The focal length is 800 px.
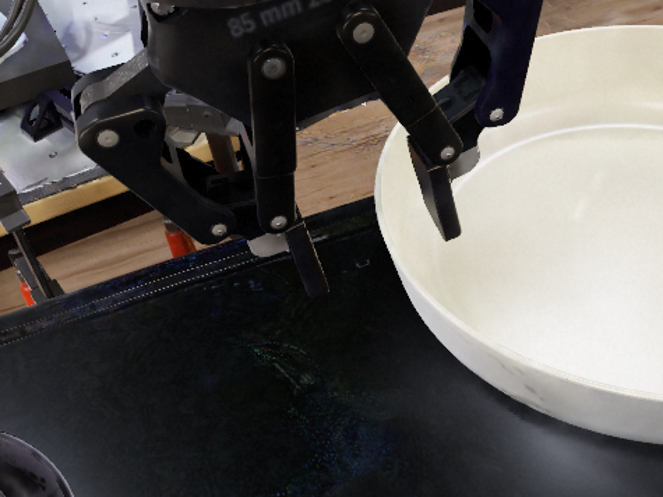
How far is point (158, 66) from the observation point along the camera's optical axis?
0.688ft

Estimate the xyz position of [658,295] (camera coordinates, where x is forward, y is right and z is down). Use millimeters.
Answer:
(421, 171, 25)

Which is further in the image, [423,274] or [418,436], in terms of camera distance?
[423,274]

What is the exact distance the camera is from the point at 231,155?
2.044 ft

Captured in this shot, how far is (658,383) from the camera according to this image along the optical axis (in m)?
0.382

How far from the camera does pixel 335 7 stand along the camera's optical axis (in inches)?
8.33

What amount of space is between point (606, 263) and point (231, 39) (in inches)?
11.78

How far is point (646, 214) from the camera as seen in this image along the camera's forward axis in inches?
18.34

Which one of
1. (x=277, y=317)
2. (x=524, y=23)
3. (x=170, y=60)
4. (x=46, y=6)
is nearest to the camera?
(x=170, y=60)

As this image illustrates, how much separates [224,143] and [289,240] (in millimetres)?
366

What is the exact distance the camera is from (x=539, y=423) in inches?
15.10

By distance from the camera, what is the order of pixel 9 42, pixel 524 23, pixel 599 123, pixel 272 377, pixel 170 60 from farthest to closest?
pixel 599 123, pixel 272 377, pixel 9 42, pixel 524 23, pixel 170 60

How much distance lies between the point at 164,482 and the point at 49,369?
106 mm

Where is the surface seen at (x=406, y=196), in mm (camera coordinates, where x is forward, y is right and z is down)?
(471, 44, -31)

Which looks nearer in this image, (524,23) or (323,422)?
(524,23)

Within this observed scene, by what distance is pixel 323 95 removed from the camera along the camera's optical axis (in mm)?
229

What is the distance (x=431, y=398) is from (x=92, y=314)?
8.04 inches

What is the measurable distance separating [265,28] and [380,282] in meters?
0.267

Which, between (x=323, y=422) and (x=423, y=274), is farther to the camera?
(x=423, y=274)

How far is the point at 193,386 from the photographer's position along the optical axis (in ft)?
1.387

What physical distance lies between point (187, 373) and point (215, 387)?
0.019m

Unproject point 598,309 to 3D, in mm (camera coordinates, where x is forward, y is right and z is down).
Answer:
(419, 139, 32)

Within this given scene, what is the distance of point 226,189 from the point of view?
255mm
